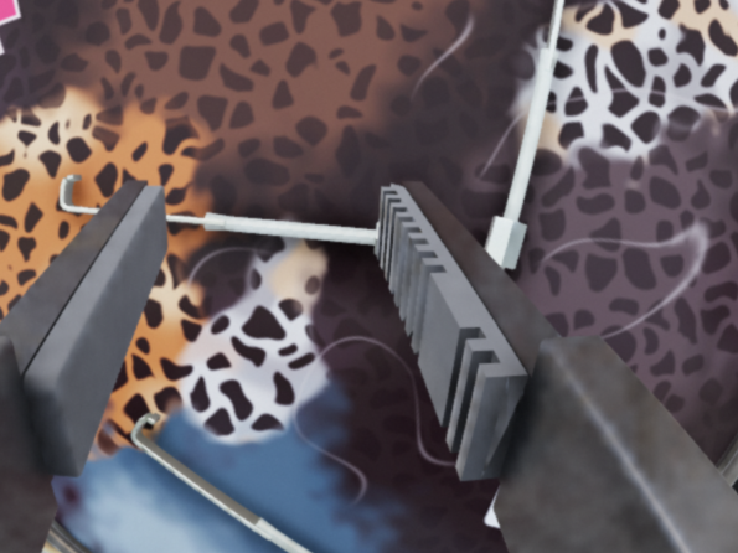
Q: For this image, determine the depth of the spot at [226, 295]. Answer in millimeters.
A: ~216 mm
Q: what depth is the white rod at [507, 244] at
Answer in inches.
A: ~7.8 in
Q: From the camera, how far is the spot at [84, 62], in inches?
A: ~8.2 in
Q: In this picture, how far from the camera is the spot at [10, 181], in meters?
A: ~0.216 m
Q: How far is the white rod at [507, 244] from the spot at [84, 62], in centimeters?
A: ~17.8 cm
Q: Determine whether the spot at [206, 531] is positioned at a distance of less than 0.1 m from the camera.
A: no
